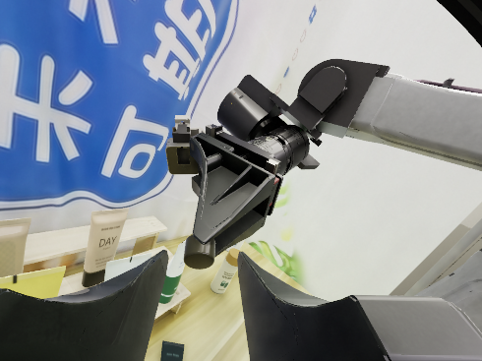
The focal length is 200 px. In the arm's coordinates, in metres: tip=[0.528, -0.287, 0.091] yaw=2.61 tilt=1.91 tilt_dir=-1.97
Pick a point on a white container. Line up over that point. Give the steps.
White container: at (224, 274)
Spot straight below the gripper: (194, 265)
Error right in the picture ≈ 0.116 m
Error up in the picture ≈ 0.231 m, after correcting for the viewing angle (in raw pixels, the point is below the landing spot)
Picture right, in the arm's axes = (cos(yaw), sin(yaw)) = (cos(2.61), sin(2.61)) = (-0.862, 0.507)
Picture up, in the arm's axes = (-sin(yaw), cos(yaw)) = (-0.507, -0.862)
Move = error right · picture right + error up · picture up = 0.116 · (-0.862, 0.507) + 0.231 · (-0.507, -0.862) = (-0.217, -0.140) m
Target = tip + move = (0.528, -0.287) + (-0.217, -0.140) = (0.311, -0.427) m
Length of the move = √((-0.217)² + (-0.140)²) = 0.258 m
Already lined up (within 0.02 m)? 0.258 ≥ 0.02, so no
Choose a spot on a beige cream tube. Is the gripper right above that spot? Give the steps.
Beige cream tube: at (108, 235)
Spot straight below the gripper: (194, 265)
Error right in the picture ≈ -0.096 m
Error up in the picture ≈ 0.099 m
Picture right, in the arm's axes = (cos(yaw), sin(yaw)) = (cos(2.61), sin(2.61)) = (-0.862, 0.507)
Picture up, in the arm's axes = (-sin(yaw), cos(yaw)) = (-0.507, -0.862)
Move = error right · picture right + error up · picture up = -0.096 · (-0.862, 0.507) + 0.099 · (-0.507, -0.862) = (0.033, -0.134) m
Target = tip + move = (0.528, -0.287) + (0.033, -0.134) = (0.561, -0.421) m
Length of the move = √(0.033² + (-0.134)²) = 0.138 m
Lined up (within 0.02 m)? 0.138 ≥ 0.02, so no
